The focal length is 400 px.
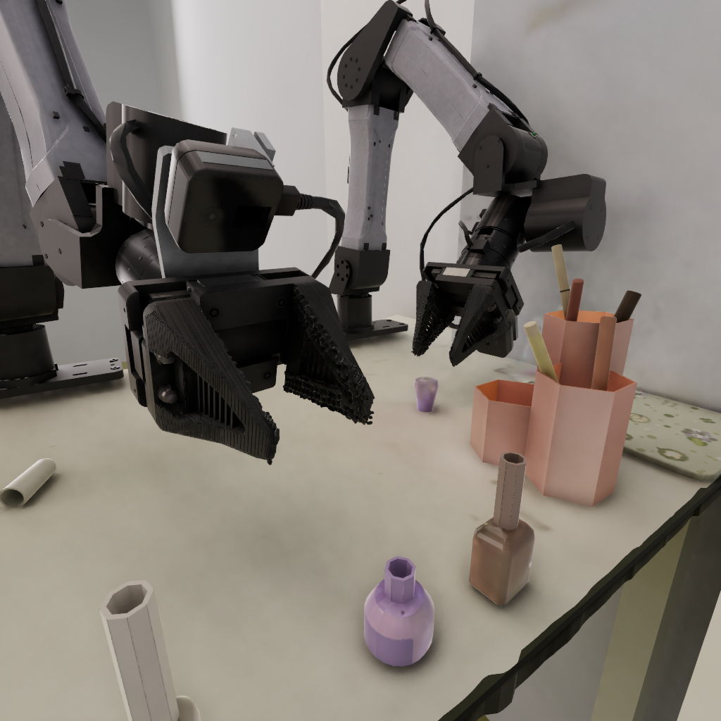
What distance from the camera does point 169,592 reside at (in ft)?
0.69

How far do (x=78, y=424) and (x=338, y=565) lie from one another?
326 millimetres

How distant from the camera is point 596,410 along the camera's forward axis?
0.26 meters

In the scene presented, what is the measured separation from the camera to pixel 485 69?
0.56 meters

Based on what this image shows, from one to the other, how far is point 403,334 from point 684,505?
528 millimetres

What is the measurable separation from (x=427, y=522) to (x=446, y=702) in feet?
0.35

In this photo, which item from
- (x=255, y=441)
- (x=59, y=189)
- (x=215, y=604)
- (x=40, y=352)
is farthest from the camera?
(x=40, y=352)

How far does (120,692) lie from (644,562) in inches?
11.70

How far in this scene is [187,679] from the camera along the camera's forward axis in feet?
0.56

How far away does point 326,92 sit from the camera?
40.88 inches

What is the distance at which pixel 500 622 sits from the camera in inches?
7.63

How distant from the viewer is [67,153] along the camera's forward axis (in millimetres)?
271

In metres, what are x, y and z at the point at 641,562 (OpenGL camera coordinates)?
(0.179, -0.129, -0.254)

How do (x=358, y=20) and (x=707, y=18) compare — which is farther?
(x=358, y=20)

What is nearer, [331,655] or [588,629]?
[331,655]

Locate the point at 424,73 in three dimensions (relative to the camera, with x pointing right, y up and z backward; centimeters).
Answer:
(7.6, 34.3, -47.7)

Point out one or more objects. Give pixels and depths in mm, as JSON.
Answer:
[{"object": "purple nail polish bottle", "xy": [398, 634], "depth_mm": 167}, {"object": "beige pencil", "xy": [565, 296], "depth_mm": 336}, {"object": "brown nail polish bottle", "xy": [495, 561], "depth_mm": 196}, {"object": "yellow stick", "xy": [536, 345], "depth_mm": 278}, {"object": "brown pencil", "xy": [603, 374], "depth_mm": 279}]

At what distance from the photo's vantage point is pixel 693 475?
0.30 meters
